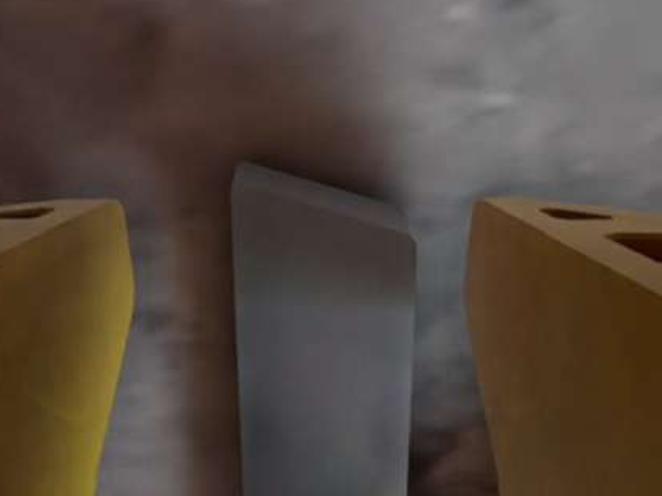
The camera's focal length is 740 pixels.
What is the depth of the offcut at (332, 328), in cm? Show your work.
Physical span ≈ 2.1 cm
Opposite edges: (236, 328), (413, 328)
Span in the image = 413 - 236 = 177 px
Depth = focal length · physical span / span in the image = 740 · 2.1 / 177 = 8.8 cm
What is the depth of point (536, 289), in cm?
6.0
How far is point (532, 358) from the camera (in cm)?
6.2
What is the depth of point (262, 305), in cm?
8.5
